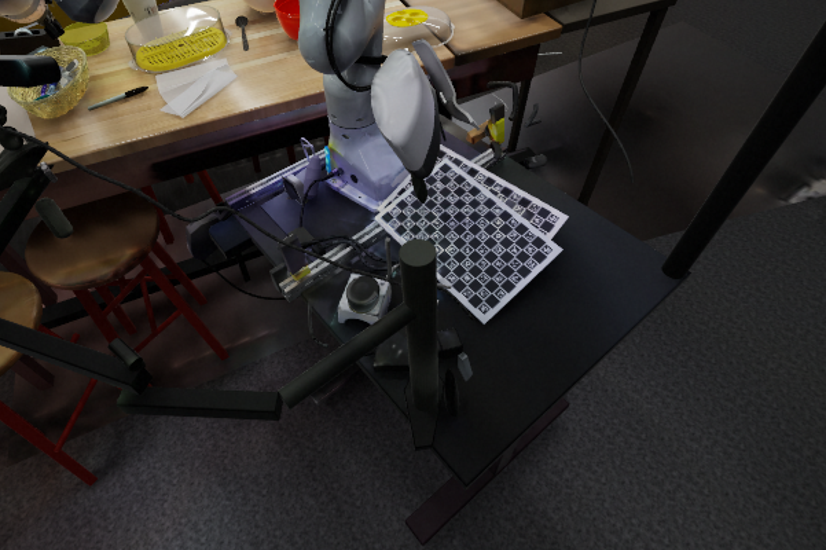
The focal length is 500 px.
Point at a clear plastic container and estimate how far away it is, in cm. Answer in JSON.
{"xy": [193, 24], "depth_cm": 124.4}
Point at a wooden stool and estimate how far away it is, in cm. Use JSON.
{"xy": [109, 238], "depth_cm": 131.9}
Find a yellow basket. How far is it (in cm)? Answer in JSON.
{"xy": [77, 85], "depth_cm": 112.2}
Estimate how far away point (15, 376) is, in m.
1.790
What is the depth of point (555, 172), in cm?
230.9
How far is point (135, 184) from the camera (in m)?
1.193
